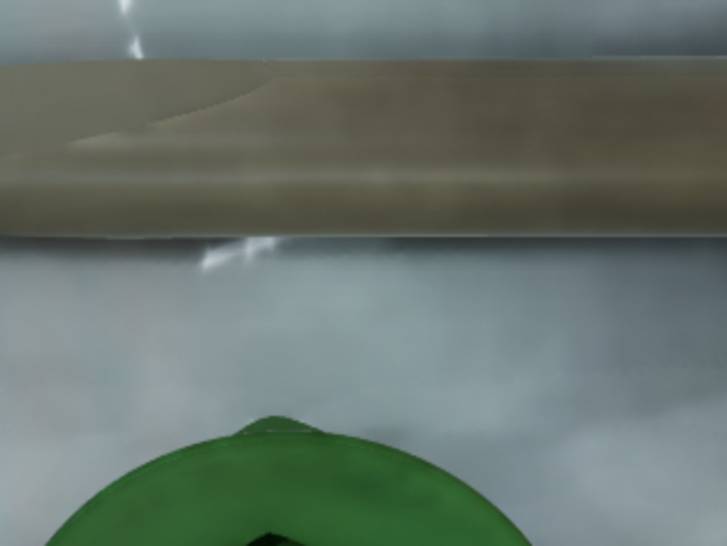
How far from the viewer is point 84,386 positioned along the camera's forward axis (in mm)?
145

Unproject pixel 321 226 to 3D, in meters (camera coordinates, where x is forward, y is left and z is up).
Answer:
(0.123, 0.003, 0.003)

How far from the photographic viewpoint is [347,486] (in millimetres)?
104

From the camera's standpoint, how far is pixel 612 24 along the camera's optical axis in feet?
0.43

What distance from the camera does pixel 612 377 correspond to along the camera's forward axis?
144 mm

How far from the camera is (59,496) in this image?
0.15m

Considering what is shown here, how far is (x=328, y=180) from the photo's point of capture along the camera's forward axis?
0.393 feet

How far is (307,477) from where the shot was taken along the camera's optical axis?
10.4 cm

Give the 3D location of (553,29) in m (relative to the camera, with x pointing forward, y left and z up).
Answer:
(0.132, -0.014, 0.018)

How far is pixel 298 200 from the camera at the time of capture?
121mm

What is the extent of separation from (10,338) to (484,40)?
0.04 m

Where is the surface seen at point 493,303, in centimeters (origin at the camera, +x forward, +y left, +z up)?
(14.1, -1.0, -0.2)

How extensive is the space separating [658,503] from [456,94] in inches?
1.76

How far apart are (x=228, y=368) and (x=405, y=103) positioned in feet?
0.11

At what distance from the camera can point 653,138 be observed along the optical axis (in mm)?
119

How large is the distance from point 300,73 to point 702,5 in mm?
31
